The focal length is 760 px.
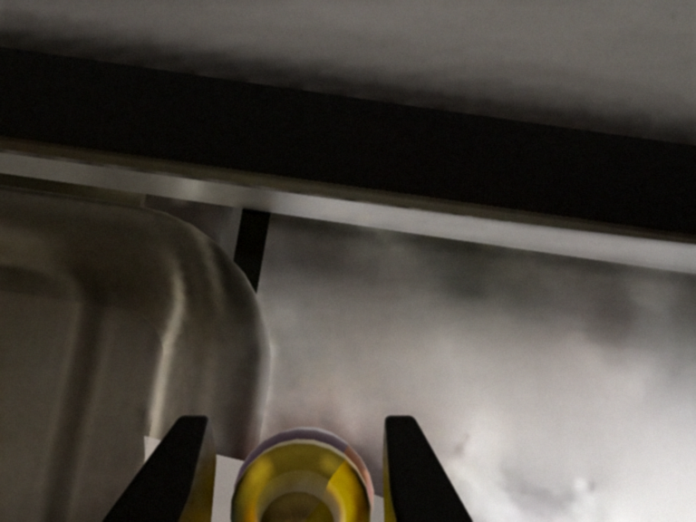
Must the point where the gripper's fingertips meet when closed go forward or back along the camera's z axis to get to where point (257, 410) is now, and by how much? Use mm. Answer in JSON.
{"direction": "forward", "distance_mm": 49}

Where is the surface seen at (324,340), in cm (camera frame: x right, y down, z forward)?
(-0.5, 1.8, 17.0)

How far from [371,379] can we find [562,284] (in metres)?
0.049

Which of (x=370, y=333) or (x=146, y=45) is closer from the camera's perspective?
(x=146, y=45)

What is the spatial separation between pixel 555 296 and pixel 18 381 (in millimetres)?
120

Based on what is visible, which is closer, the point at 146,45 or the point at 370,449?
the point at 146,45

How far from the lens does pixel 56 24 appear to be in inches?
4.80

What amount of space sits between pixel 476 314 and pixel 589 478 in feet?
0.141

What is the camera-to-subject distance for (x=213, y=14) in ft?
0.334

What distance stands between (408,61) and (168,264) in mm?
74

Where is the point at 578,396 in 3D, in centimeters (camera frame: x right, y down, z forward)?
(5.1, 3.0, 16.8)

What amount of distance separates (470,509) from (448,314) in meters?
0.043

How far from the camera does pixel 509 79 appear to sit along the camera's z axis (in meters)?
0.115

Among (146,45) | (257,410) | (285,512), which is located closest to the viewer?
(285,512)

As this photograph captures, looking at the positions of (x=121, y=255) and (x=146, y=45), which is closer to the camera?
(x=146, y=45)

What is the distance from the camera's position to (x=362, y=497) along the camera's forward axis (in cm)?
11.3

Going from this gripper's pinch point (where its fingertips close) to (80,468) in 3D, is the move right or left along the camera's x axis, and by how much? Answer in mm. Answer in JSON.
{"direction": "left", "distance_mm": 50}

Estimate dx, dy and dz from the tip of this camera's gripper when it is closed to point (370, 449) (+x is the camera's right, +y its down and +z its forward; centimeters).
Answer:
(1.2, 1.6, 5.7)

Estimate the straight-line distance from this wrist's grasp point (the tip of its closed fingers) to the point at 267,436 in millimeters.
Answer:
60

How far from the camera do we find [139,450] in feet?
0.529

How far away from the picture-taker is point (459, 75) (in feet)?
0.386

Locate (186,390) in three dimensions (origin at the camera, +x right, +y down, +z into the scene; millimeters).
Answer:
(-33, 27, 157)

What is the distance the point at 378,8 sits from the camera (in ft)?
0.287

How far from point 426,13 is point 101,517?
0.125 meters

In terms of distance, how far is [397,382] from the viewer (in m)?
0.169

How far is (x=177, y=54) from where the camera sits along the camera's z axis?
0.436 feet

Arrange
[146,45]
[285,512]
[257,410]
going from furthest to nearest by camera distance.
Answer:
[257,410], [146,45], [285,512]
